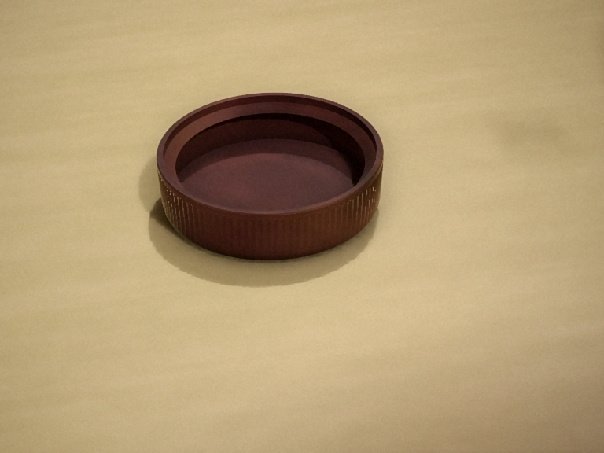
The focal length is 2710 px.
- depth at the dark red bottle cap @ column 289, row 193 (inches): 19.7
- 3D dist the spot at column 514, row 351 to the dark red bottle cap @ column 289, row 193 (inches): 2.4
- depth of the spot at column 163, row 212 (inches): 19.7
- the spot at column 514, row 351 z distance from camera (inches): 18.2
- estimated depth of the spot at column 528, row 382 (inches): 17.9
- viewer distance to the spot at column 337, row 292 (inches): 18.8
